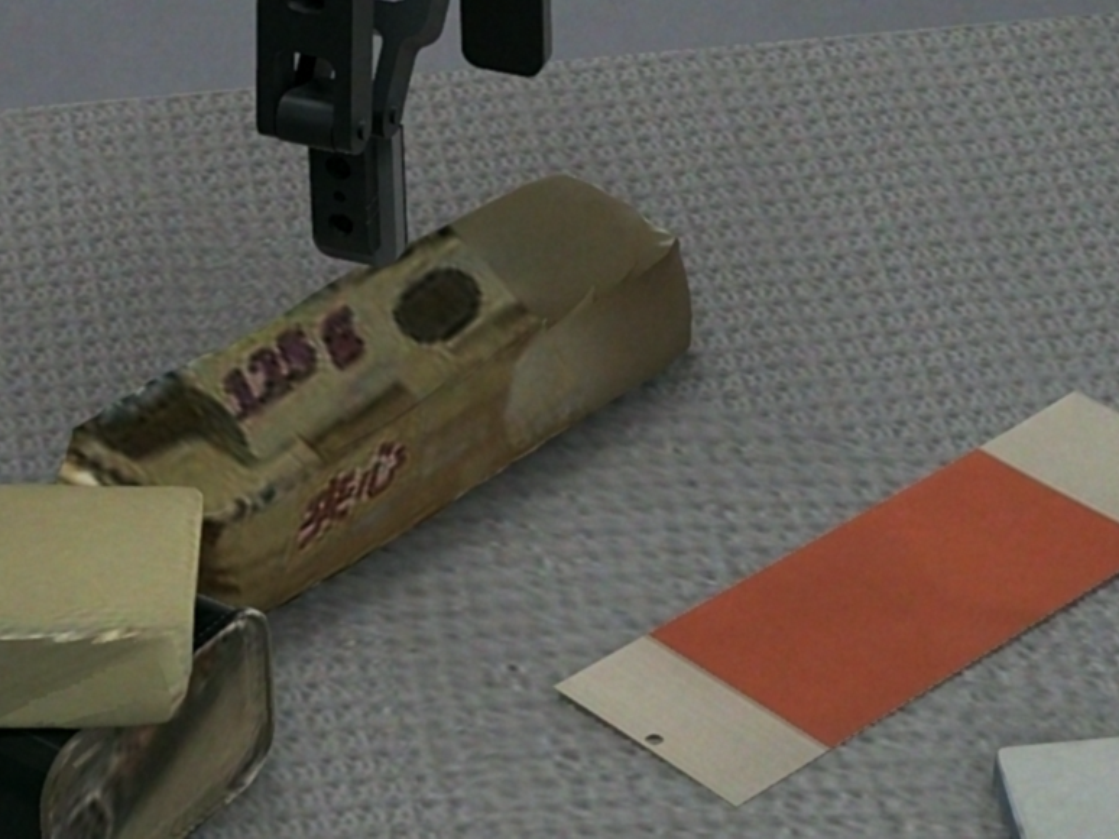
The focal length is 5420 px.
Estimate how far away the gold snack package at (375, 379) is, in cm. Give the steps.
Physical span ≈ 7.2 cm
Edge pixels: (323, 287), (448, 505)
Apparent span = √((448 − 323)² + (505 − 287)²) = 251 px
Depth = focal length × physical span ÷ apparent span = 5420 × 7.2 ÷ 251 = 155.5 cm
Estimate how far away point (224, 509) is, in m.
1.459
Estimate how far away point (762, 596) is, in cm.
148.3
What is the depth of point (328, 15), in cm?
123.2
